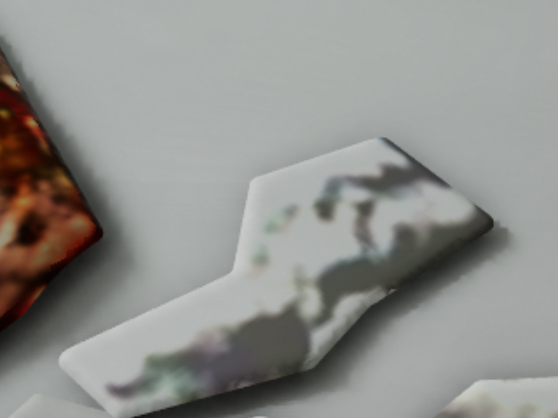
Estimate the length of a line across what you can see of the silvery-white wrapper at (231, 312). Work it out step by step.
True span ≈ 12.3 cm
Edges: (106, 410), (422, 165)
Apparent span = √((422 - 106)² + (410 - 165)²) = 400 px
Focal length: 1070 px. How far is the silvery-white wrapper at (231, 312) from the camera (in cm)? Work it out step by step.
Depth = focal length · true span / apparent span = 1070 · 12.3 / 400 = 32.9 cm
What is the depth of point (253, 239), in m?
0.330
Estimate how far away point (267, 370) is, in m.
0.301
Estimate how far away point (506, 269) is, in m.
0.329
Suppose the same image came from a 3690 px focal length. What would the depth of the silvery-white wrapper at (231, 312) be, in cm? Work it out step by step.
Depth = focal length · true span / apparent span = 3690 · 12.3 / 400 = 113.5 cm
